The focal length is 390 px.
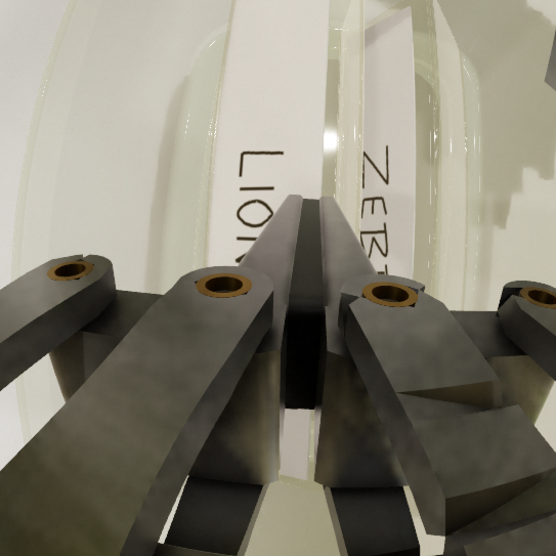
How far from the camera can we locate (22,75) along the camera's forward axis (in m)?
0.185

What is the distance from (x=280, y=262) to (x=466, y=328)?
0.096 feet

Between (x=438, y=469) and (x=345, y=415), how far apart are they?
2.2cm

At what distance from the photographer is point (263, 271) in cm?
5.6

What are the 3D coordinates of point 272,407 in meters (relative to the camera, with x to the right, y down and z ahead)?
(-0.001, 0.014, 0.041)

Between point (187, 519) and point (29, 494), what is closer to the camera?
point (29, 494)

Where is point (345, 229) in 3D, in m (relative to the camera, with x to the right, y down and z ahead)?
(0.014, -0.010, 0.076)

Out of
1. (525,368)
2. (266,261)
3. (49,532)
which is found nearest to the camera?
(49,532)

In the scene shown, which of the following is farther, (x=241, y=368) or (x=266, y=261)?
(x=266, y=261)

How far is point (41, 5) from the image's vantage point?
0.597ft

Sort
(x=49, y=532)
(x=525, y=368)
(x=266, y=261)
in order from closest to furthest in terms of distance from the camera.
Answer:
(x=49, y=532) → (x=525, y=368) → (x=266, y=261)

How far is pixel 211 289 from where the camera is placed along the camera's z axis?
0.042 metres

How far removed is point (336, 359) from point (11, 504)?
3.1 cm

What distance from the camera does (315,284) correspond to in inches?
2.14

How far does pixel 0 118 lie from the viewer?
18.8 centimetres

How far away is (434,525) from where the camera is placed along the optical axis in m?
0.017

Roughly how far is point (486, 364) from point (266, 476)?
1.26 inches

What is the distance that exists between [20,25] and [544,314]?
1.022ft

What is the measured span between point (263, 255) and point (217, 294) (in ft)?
0.080

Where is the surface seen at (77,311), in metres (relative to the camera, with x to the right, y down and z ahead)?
(-0.021, 0.004, 0.037)

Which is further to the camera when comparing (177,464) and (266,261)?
(266,261)

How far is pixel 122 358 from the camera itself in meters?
0.028

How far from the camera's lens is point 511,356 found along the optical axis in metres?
0.035
